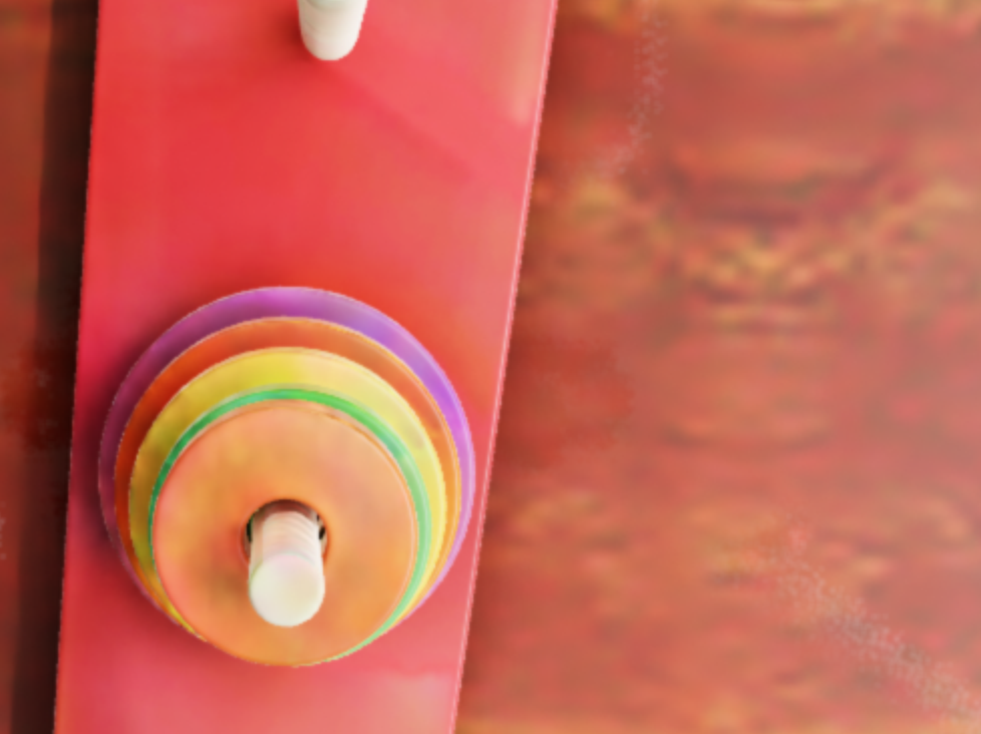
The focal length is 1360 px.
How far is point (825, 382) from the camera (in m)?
0.202
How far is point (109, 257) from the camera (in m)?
0.187
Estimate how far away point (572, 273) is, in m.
0.198
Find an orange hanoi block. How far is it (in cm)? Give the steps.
Location: (360, 522)
Edge pixels: (152, 532), (419, 532)
Span in pixels = 419 - 152 = 267 px
Physical span ≈ 3.0 cm
Depth = focal length × physical span / span in pixels = 1360 × 3.0 / 267 = 15.3 cm
